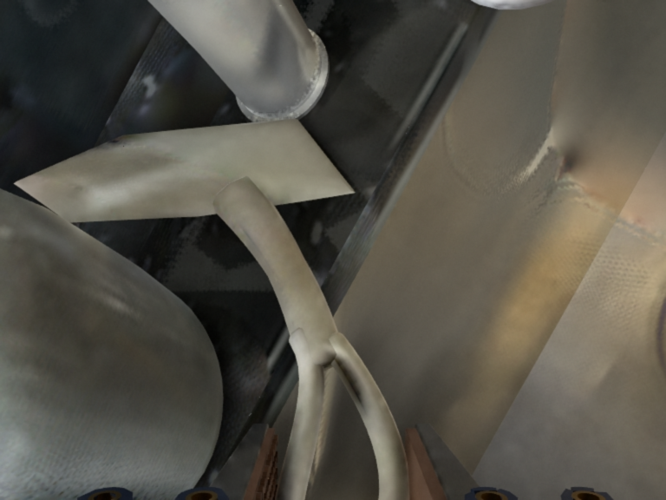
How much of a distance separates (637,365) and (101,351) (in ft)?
0.971

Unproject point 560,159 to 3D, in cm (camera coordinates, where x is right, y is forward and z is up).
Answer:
(13.4, 35.7, 5.3)

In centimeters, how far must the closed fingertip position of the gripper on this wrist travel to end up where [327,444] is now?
13.9

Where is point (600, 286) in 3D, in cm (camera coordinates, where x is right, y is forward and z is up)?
(15.4, 34.9, -2.1)

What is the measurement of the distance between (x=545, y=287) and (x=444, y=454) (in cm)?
23.1

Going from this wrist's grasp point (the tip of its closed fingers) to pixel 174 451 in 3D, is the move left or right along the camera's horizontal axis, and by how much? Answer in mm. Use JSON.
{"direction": "left", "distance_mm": 53}

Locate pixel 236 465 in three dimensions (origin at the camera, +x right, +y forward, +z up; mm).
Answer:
(-23, 143, -51)

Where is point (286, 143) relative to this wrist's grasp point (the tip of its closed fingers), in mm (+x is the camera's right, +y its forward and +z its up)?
(-20, 54, 102)

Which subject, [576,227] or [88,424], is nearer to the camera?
[88,424]

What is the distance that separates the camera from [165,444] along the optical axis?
183mm

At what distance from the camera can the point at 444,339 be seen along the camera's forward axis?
35.5 centimetres

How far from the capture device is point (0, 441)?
0.414ft

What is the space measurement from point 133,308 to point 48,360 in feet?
0.124

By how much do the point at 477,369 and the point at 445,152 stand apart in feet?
0.495

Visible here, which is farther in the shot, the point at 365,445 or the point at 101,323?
the point at 365,445

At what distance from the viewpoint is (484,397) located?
360 millimetres

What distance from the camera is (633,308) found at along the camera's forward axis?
13.41 inches

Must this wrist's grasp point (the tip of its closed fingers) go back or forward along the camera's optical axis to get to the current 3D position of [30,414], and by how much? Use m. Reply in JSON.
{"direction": "back", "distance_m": 0.046}

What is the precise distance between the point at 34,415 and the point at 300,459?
0.070 m

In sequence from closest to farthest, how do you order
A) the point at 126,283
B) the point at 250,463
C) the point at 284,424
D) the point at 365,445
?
1. the point at 250,463
2. the point at 126,283
3. the point at 284,424
4. the point at 365,445

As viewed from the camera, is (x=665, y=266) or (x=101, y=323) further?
(x=665, y=266)

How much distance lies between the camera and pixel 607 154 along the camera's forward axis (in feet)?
1.177

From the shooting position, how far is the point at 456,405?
14.27 inches

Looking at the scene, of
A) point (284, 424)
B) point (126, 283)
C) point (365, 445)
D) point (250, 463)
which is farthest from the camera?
point (365, 445)

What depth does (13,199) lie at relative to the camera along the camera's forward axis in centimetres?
14.4

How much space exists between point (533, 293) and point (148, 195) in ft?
0.782

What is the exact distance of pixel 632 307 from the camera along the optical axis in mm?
341
